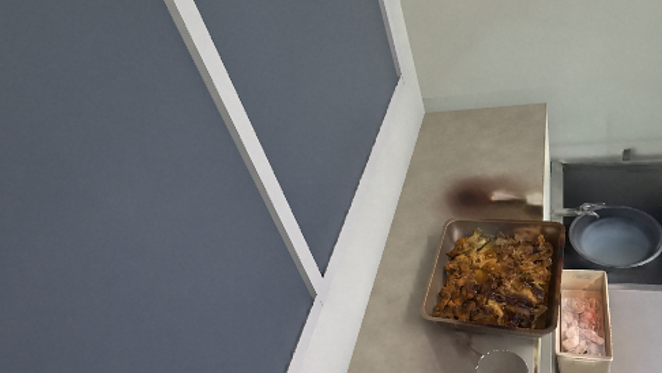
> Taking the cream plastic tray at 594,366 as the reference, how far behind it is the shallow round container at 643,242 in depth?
0.6 m
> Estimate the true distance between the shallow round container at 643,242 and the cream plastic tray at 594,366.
0.8 m
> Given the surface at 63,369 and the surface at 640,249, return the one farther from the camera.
the surface at 640,249
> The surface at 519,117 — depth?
1.8 m
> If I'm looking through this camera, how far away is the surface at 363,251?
1.4 m
